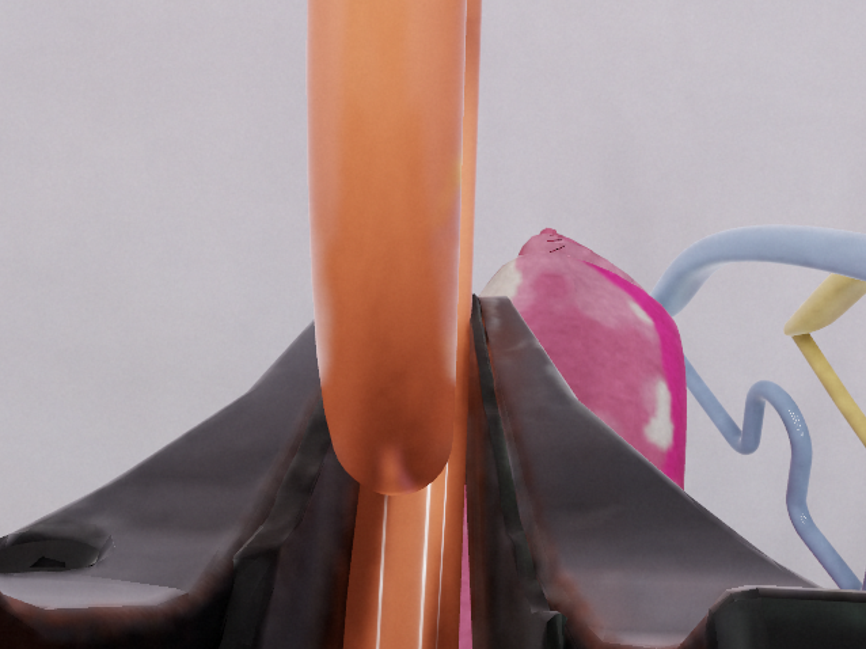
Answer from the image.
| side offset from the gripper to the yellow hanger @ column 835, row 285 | 9.7 centimeters right |
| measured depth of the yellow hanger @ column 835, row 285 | 31.2 centimeters |
